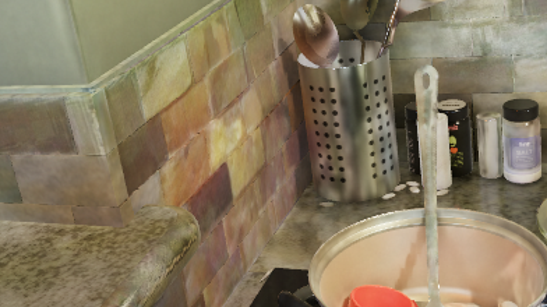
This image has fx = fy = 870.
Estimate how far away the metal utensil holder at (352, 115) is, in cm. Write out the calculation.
True size ≈ 11.1 cm
Edges: (305, 125), (394, 117)
Apparent size = √((394 - 305)² + (125 - 117)²) = 89 px
Depth = focal length · true size / apparent size = 870 · 11.1 / 89 = 108.5 cm
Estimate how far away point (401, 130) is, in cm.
116.9
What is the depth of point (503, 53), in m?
1.075
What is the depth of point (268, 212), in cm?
102.8
